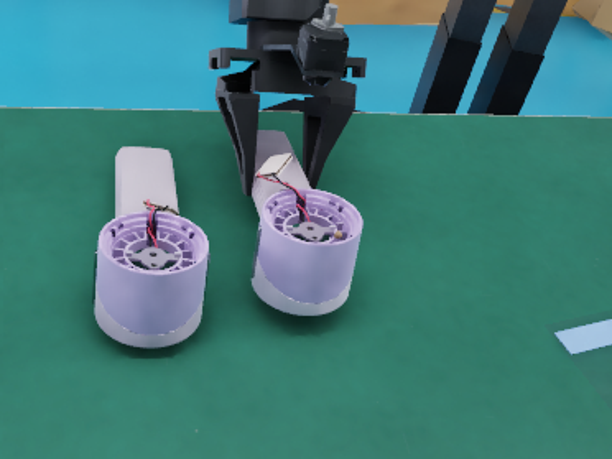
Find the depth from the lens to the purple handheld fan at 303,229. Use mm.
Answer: 497mm.
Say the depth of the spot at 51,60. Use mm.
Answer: About 1954mm.
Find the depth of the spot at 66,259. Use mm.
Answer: 519mm or so.
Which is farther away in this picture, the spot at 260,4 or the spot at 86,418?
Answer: The spot at 260,4, by depth.
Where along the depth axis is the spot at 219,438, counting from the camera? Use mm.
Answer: 440mm or so.
